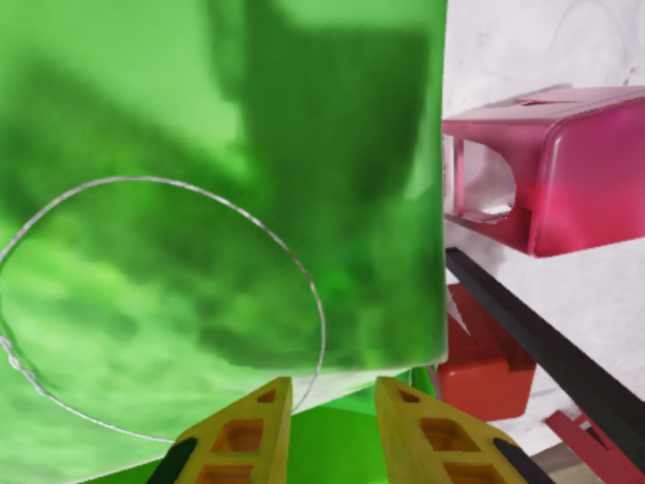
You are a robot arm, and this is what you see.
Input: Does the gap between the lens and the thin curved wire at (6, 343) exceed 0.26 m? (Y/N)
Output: N
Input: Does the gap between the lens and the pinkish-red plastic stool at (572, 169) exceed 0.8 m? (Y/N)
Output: N
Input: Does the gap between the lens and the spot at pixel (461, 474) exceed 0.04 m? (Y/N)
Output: Y
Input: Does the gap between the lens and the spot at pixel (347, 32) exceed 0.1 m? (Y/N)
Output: N
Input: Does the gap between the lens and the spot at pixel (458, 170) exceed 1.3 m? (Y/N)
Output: N
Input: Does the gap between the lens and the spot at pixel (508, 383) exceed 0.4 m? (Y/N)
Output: Y
